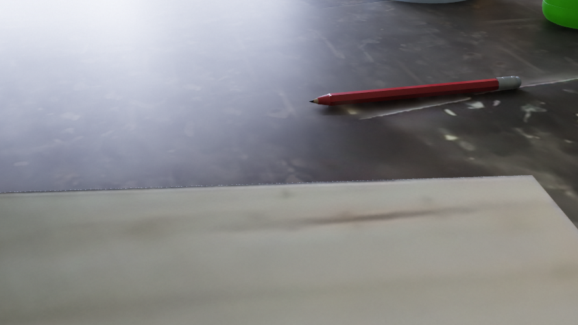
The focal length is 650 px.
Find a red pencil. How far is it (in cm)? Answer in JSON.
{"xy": [481, 84], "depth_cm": 38.2}
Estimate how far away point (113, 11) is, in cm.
54.7
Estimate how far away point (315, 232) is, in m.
0.222
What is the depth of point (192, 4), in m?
0.571
